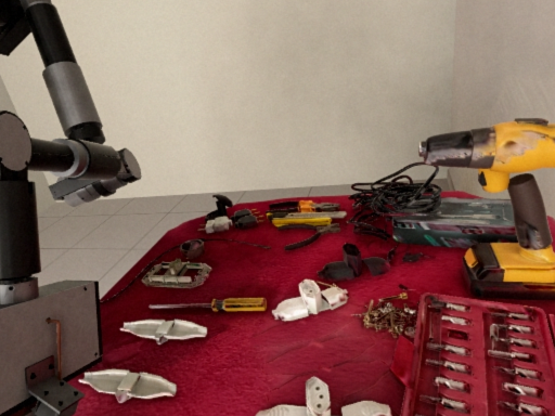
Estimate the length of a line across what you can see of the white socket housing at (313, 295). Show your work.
Physical size ~ 8.8 cm
Endpoints: (277, 305), (340, 288)
Size in the image = sqrt((340 - 277)**2 + (305 - 288)**2) = 65 px
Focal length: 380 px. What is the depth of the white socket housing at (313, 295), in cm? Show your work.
Distance = focal length * physical size / size in the image = 380 * 8.8 / 65 = 51.4 cm
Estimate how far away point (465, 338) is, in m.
0.41
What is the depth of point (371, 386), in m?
0.39
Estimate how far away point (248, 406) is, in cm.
39.3
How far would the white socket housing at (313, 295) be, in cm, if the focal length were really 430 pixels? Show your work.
Distance = focal length * physical size / size in the image = 430 * 8.8 / 65 = 58.2 cm
